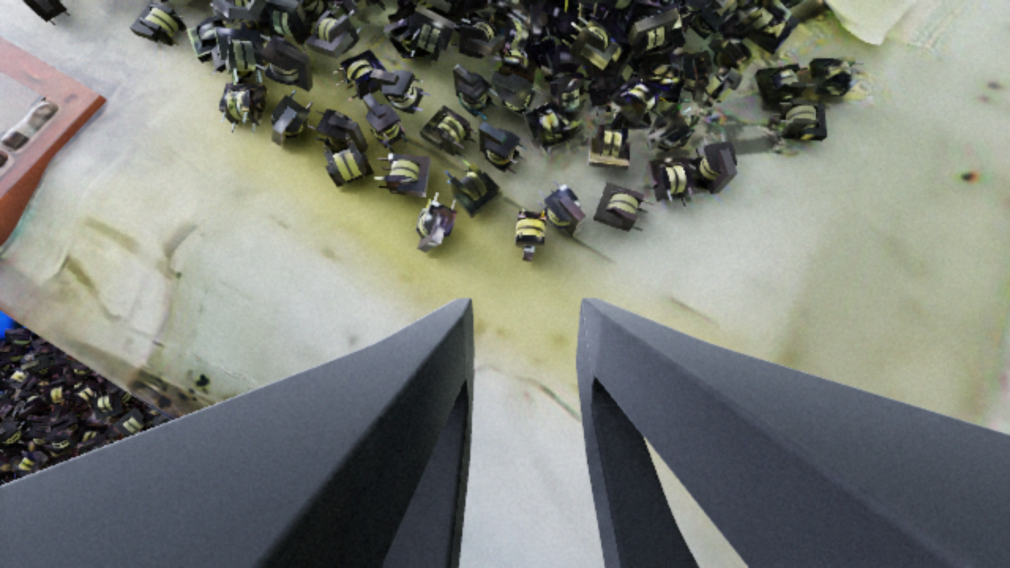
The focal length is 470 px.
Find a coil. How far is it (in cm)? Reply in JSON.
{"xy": [532, 224], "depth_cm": 16.3}
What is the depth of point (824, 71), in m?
0.193
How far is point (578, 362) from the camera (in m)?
0.082
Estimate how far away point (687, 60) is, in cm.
18.9
